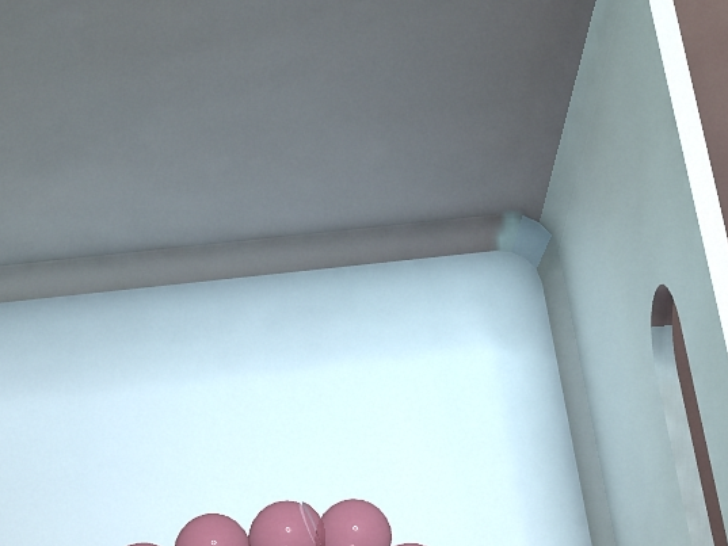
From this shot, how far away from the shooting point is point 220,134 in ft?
1.164

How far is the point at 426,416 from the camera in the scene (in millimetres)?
381

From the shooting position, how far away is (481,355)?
0.386 meters

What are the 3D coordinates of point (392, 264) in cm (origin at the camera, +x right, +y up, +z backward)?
(0.5, 0.1, -39.3)

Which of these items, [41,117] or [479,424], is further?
[479,424]

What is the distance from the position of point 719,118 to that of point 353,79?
0.267 ft

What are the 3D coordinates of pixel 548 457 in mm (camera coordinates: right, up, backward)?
(31, -31, -379)

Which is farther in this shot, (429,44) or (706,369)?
(429,44)

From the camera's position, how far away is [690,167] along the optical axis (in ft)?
0.978

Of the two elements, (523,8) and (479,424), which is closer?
(523,8)

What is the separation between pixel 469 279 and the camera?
392 millimetres

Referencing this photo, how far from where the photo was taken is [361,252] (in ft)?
1.284

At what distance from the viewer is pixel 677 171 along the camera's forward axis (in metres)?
0.303

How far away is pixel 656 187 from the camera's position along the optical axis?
12.42 inches

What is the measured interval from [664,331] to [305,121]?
2.63 inches

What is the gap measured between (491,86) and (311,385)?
0.063 metres

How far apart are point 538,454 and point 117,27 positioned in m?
0.107
